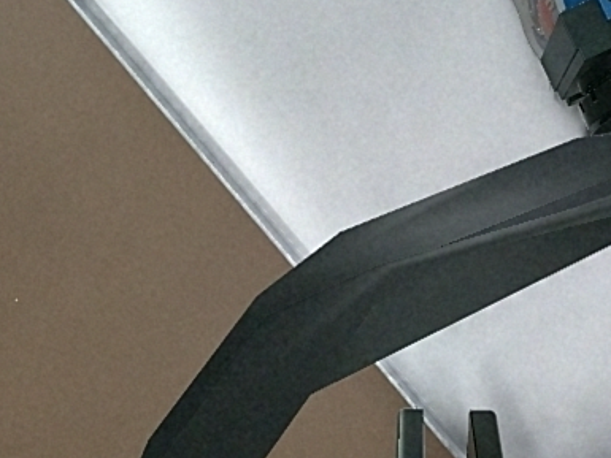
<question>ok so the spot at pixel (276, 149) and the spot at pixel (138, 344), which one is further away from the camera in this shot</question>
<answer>The spot at pixel (138, 344), it's more distant.</answer>
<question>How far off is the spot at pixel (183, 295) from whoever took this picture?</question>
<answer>It's roughly 392 mm from the lens.</answer>
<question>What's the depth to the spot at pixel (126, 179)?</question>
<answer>Around 396 mm.</answer>
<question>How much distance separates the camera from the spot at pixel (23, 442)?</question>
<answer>Maybe 396 mm.</answer>
